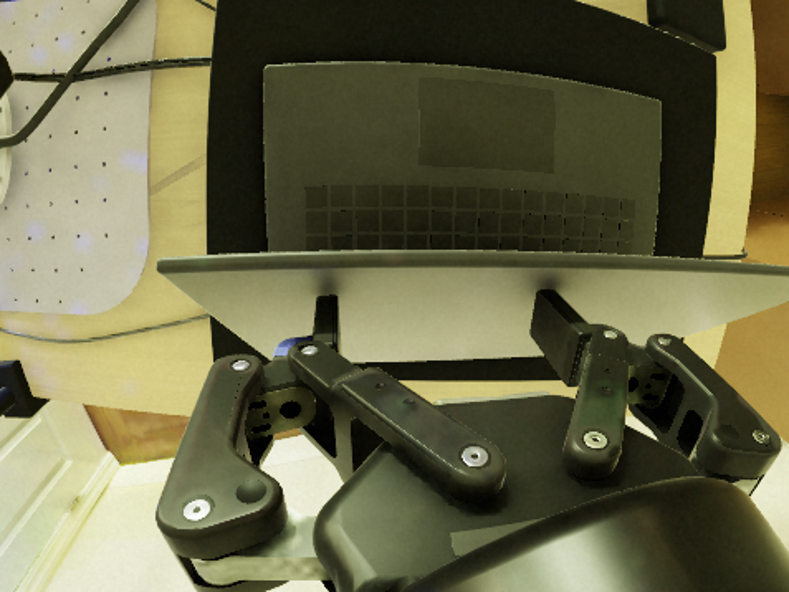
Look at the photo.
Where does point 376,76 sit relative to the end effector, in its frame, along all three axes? Left 1.1 centimeters, up 10.1 centimeters, forward 17.8 centimeters.
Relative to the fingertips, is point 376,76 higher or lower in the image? Higher.
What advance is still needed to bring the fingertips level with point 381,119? 17.3 centimeters.
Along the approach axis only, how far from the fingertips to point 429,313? 1.4 centimeters.
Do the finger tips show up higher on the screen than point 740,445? Yes.
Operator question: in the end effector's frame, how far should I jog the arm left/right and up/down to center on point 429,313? Right 0.1 centimeters, down 1.1 centimeters.
